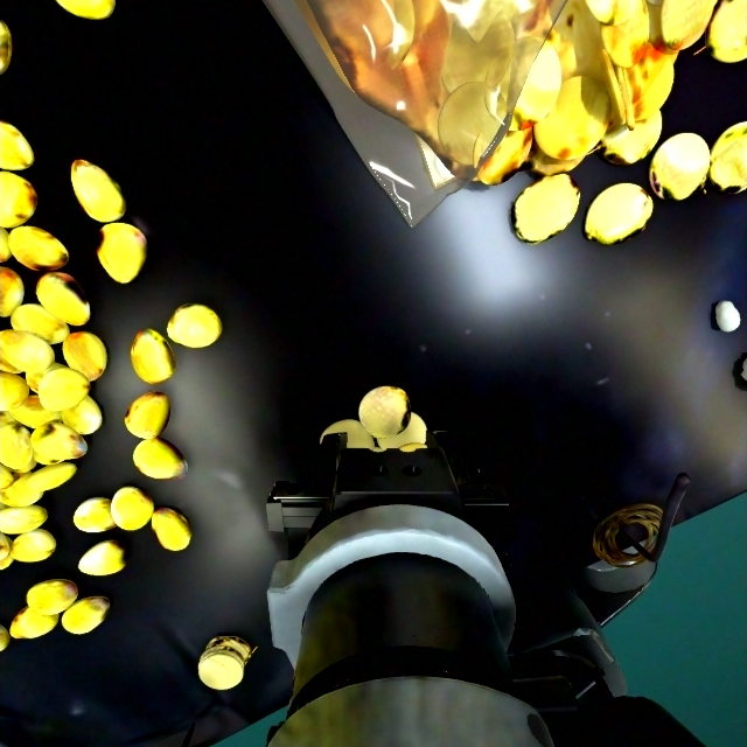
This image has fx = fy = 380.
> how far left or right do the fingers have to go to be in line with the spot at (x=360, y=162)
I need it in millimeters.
Estimate: 14 mm left.
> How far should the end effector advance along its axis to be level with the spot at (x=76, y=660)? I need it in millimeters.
Approximately 26 mm.
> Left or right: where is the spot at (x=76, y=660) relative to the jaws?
My answer: left.
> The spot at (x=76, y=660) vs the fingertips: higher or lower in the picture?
The spot at (x=76, y=660) is lower in the picture.
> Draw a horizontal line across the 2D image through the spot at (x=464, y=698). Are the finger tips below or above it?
The finger tips appear above the spot at (x=464, y=698) in the 2D image.
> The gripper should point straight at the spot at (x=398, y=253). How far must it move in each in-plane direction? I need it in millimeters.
Needs 8 mm right and 96 mm up to point at the spot at (x=398, y=253).
